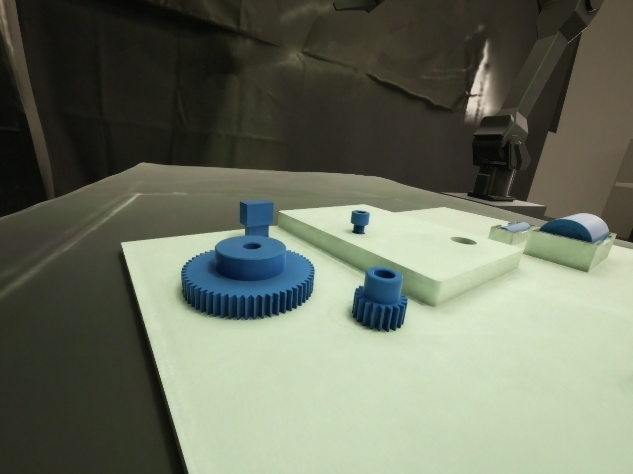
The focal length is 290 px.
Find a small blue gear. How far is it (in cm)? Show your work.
Location: (385, 301)
Endpoints: (375, 327), (386, 267)
Apparent span = sqrt((386 - 375)^2 + (327 - 267)^2) = 61 px
Real span ≈ 2.5 cm
Distance from the camera = focal length * real span / apparent span = 290 * 2.5 / 61 = 11.9 cm
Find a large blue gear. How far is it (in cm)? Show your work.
Location: (255, 278)
Endpoints: (181, 277), (314, 277)
Apparent span = 314 - 181 = 133 px
Real span ≈ 5.8 cm
Distance from the camera = focal length * real span / apparent span = 290 * 5.8 / 133 = 12.6 cm
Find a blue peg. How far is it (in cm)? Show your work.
Location: (254, 219)
Endpoints: (239, 218), (272, 218)
Apparent span = 272 - 239 = 33 px
Real span ≈ 2.3 cm
Distance from the camera = focal length * real span / apparent span = 290 * 2.3 / 33 = 20.2 cm
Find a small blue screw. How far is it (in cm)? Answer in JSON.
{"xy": [362, 217], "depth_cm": 19.2}
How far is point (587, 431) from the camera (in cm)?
7.9
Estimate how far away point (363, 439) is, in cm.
7.2
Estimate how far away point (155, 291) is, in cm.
13.1
